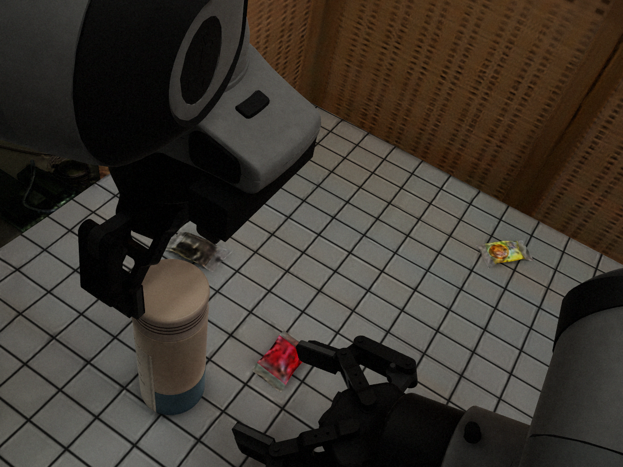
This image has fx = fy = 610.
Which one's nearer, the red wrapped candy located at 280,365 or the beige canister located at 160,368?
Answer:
beige canister
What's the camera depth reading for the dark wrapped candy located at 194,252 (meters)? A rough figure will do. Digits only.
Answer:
0.73
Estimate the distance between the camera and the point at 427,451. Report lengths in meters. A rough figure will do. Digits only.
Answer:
0.40
